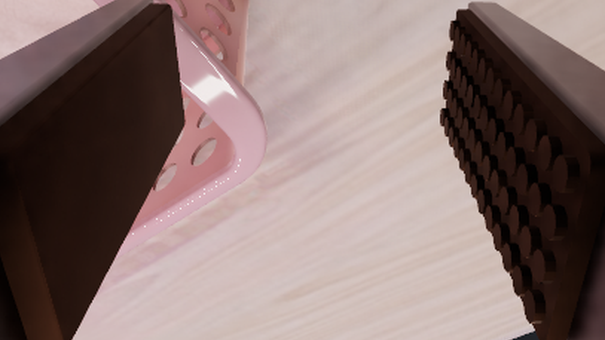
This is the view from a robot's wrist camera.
The actual distance between the spot at (518, 236) and the spot at (106, 77) is close to 1.9 inches.
The vector from the spot at (555, 72) to the spot at (26, 37) has a length of 7.5 inches.
Seen from the camera, of the spot at (81, 30) and the spot at (26, 37) the further one is the spot at (26, 37).
In this image, the depth of the spot at (555, 72) is roughly 2.3 inches.
The camera sees the spot at (518, 236) at a depth of 2.4 inches.
From the lens, the spot at (506, 67) is about 2.6 inches away.
The spot at (106, 77) sits 2.5 inches from the camera.
The estimated depth of the spot at (64, 39) from the camera is 2.7 inches.
